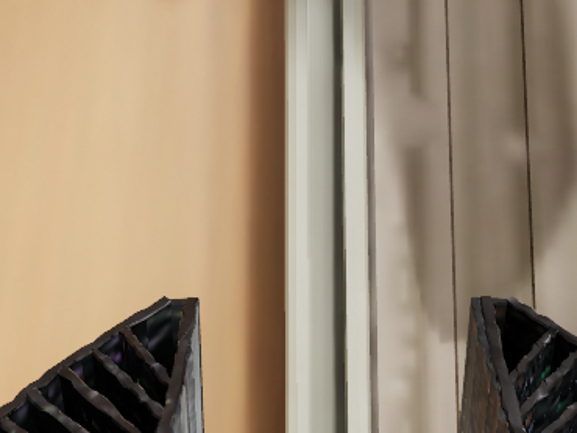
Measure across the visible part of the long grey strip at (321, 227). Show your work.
Real span ≈ 1.1 cm
Endpoints: (285, 227), (368, 227)
Apparent span = 368 − 285 = 83 px
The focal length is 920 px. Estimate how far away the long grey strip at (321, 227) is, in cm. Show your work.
Depth = focal length × real span / apparent span = 920 × 1.1 / 83 = 12.2 cm
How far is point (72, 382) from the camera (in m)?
0.090
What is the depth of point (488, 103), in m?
0.132
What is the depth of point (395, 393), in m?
0.125
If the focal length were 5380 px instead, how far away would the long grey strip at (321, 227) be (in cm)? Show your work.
Depth = focal length × real span / apparent span = 5380 × 1.1 / 83 = 71.3 cm
